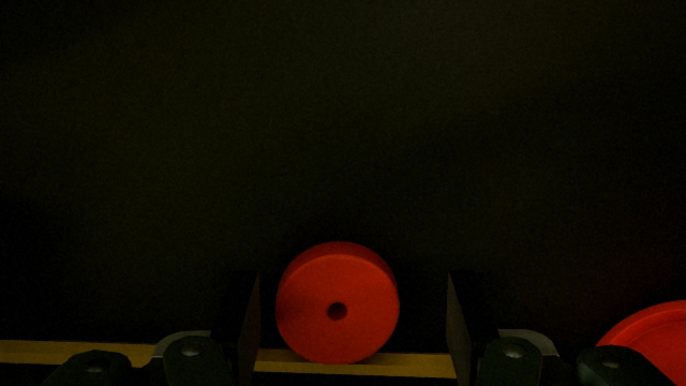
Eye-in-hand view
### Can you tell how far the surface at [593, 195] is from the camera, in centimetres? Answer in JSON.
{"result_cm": 20.4}

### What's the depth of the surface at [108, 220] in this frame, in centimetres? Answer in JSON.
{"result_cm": 20.6}

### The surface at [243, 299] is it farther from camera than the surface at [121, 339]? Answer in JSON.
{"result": false}

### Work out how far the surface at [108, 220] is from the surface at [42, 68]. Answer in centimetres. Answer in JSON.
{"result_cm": 4.4}

